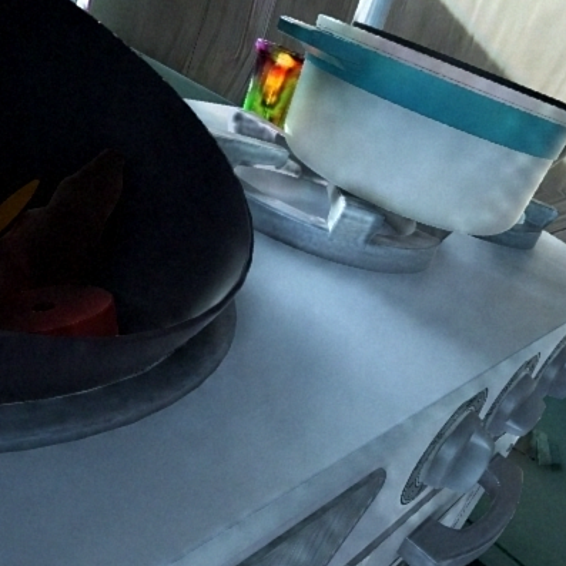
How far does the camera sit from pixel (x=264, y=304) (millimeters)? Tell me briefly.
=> 199 millimeters, roughly.
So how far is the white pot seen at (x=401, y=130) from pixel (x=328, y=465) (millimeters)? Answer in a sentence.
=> I'd say 141 millimeters.
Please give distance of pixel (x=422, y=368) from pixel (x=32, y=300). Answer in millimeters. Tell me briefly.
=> 120 millimeters or so.
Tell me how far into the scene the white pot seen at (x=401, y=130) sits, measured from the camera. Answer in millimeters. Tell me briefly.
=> About 235 millimeters from the camera.
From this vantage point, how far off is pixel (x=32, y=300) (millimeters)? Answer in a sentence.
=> That's 174 millimeters.
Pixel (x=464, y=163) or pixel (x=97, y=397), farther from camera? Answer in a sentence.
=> Pixel (x=464, y=163) sits farther back.
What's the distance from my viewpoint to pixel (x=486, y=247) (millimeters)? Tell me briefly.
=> Estimated at 376 millimeters.
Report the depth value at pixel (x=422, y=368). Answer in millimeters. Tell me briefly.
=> Somewhere near 199 millimeters.
